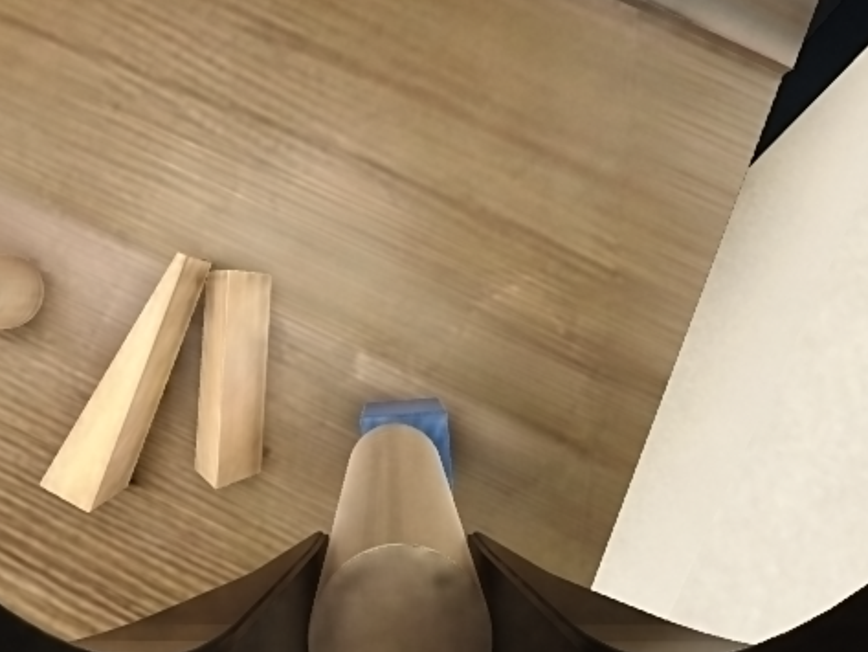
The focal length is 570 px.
| sensor-to-wooden triangular prism at column 222, row 364 distance (centimeters) | 20.0 |
| distance the wooden wedge at column 109, row 454 to the tall wooden cylinder at column 377, row 586 (centimeters) | 13.9 |
| the wooden triangular prism at column 222, row 364 aperture needed (centimeters) | 2.4 |
